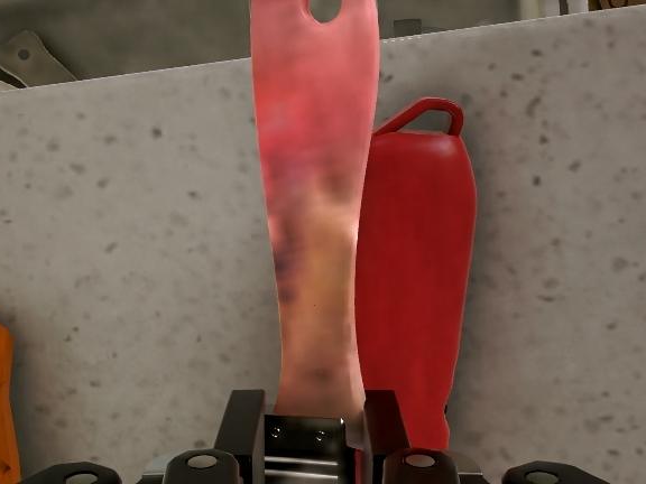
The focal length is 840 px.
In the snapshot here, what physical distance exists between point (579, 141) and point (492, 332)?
6.0cm

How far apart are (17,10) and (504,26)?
278 mm

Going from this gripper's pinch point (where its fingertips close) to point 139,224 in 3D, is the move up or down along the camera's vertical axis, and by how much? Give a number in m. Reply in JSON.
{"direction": "up", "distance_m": 0.047}

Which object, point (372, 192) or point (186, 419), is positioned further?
point (186, 419)

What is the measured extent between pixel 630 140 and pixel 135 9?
265 millimetres

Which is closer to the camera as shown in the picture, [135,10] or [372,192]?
[372,192]

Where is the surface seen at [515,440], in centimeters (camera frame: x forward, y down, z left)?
(25.0, 5.9, -5.7)

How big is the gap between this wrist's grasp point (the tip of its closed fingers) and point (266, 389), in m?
0.08

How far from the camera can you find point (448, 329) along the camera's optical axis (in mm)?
227

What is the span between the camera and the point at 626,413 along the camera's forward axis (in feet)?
0.80

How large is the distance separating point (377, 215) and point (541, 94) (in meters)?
0.06

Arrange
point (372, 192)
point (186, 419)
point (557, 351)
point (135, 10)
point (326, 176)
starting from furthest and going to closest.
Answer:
point (135, 10) > point (186, 419) > point (557, 351) > point (372, 192) > point (326, 176)

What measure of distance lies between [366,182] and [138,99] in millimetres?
78

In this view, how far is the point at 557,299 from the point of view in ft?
0.79

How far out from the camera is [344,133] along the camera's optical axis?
16.0 cm

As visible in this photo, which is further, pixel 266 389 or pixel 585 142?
pixel 266 389

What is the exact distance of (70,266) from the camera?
0.26 m

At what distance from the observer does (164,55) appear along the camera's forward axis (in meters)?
0.41

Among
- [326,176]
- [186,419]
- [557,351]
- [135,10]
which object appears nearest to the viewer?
[326,176]

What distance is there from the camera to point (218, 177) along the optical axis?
0.25 meters

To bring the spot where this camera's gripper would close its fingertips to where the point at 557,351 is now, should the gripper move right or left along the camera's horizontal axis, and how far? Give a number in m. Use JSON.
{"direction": "right", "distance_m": 0.070}

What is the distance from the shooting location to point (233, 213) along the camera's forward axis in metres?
0.25

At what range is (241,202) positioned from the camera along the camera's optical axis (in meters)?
0.25

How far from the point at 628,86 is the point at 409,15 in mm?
179

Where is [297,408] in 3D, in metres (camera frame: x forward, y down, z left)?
(0.172, 0.034, 0.005)

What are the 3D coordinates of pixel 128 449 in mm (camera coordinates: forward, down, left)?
(271, 67, 63)

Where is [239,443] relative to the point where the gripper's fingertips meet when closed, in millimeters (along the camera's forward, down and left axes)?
(-32, -6, 12)
